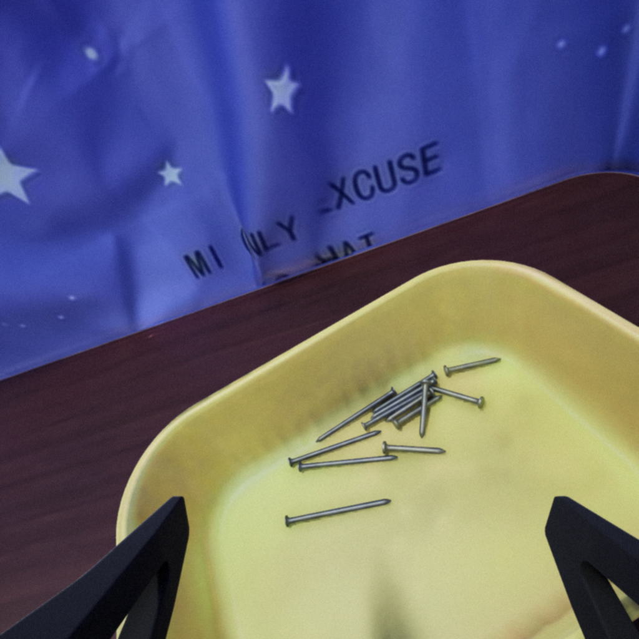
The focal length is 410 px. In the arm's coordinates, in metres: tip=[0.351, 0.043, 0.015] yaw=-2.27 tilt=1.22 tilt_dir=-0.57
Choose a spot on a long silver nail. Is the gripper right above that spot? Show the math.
Long silver nail: pixel (384, 502)
Where the gripper would land: (429, 599)
Gap right in the image ≈ -0.015 m
Gap up in the image ≈ 0.045 m
Image right, in the arm's axes = (cos(yaw), sin(yaw)) = (cos(-2.27), sin(-2.27)) = (-0.644, -0.765)
Image up, in the arm's axes = (-sin(yaw), cos(yaw)) = (0.765, -0.644)
Move = gap right × image right + gap up × image up = -0.015 × (-0.644, -0.765) + 0.045 × (0.765, -0.644) = (0.044, -0.018) m
New position = tip + move = (0.351, 0.043) + (0.044, -0.018) = (0.395, 0.025) m
Length of the move = √(0.044² + (-0.018)²) = 0.048 m
Lined up (within 0.02 m)? 0.048 ≥ 0.02, so no
